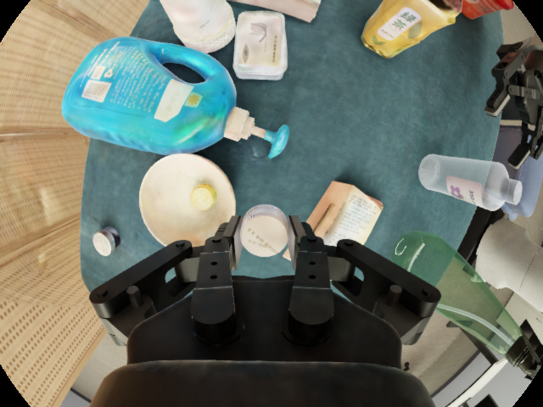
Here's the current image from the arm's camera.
Who's farther from the camera here, the surface at (127, 257) or the clear water bottle at (488, 195)?
Answer: the surface at (127, 257)
From this vantage point, how far off is the blue detergent bottle at (129, 114)?
Answer: about 18 cm
I'm wondering how far the clear water bottle at (488, 195) is from the surface at (327, 171).
Answer: about 21 cm
Along the viewing direction, how far away is the surface at (321, 86)?
Answer: about 25 cm
Give the depth of the surface at (397, 309) relative to the camera.
Answer: about 6 cm
how far away is the surface at (272, 81) from the camera in this shot
Answer: about 25 cm
Need the farther of the surface at (327, 171) and the surface at (282, 294) from the camera.
Answer: the surface at (327, 171)
Estimate the camera's range to the surface at (345, 36).
Answer: about 23 cm
